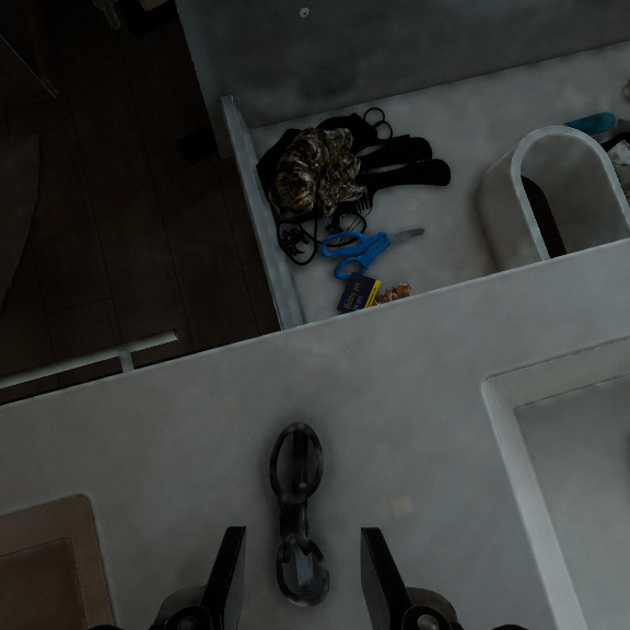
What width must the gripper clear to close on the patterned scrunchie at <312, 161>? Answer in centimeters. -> 10.1 cm
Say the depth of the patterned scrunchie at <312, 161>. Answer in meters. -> 0.402 m
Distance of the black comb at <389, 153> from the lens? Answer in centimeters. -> 46.4 cm
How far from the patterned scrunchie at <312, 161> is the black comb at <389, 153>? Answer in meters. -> 0.127 m
